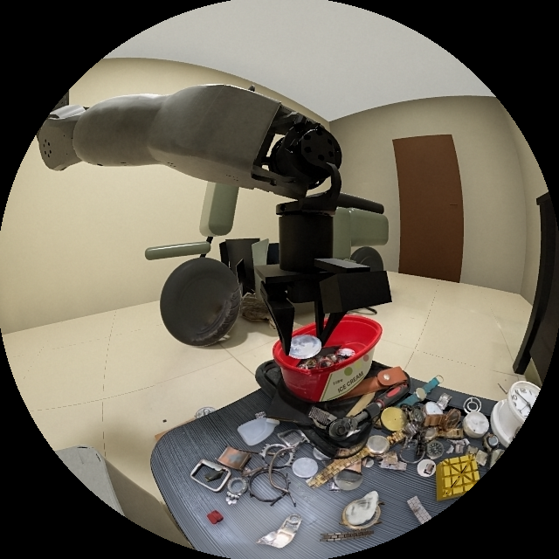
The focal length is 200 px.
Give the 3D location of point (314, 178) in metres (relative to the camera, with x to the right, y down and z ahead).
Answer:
(0.033, -0.094, 0.164)

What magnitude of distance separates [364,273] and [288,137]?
0.451 feet

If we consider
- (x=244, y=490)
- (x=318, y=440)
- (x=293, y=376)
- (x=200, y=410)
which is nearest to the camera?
(x=244, y=490)

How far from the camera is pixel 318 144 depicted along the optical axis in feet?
0.471

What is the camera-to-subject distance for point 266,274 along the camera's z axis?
174mm

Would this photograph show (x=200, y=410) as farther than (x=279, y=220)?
Yes

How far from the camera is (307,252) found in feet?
0.577

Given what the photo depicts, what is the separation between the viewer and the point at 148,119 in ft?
0.383

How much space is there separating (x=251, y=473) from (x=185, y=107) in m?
0.379

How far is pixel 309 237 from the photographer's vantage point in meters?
0.172

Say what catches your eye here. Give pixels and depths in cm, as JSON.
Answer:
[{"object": "ratchet wrench", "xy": [347, 429], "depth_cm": 17.1}, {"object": "pale grey disc", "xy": [307, 471], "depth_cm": 14.1}, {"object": "large silver disc", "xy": [297, 349], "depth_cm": 22.3}]

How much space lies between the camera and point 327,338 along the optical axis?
0.222 m

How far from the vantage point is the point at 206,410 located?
1.181ft

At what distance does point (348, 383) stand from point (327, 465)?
12.5cm

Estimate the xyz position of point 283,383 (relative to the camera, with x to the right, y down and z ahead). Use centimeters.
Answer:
(0.6, 16.6, 28.3)

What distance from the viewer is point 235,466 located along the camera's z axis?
5.60 inches

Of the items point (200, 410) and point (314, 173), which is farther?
point (200, 410)

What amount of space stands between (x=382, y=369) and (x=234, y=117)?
1.367ft
